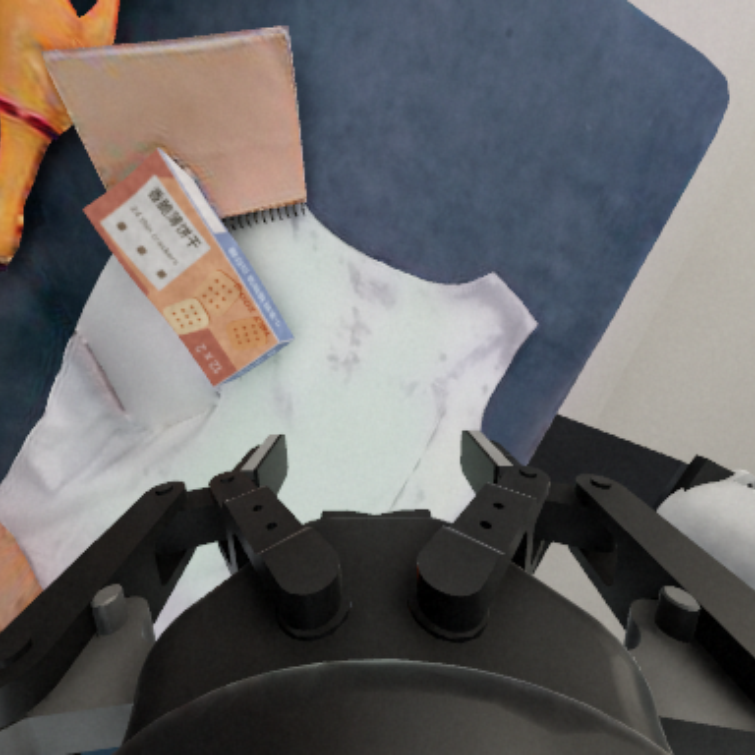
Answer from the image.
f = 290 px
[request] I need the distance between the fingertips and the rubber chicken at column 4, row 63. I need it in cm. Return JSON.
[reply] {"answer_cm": 42.0}
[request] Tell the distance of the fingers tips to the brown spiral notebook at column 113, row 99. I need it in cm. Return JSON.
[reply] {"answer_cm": 37.3}
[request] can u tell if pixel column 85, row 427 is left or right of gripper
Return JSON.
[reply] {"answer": "left"}
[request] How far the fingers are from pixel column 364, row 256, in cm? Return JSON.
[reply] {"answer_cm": 24.1}
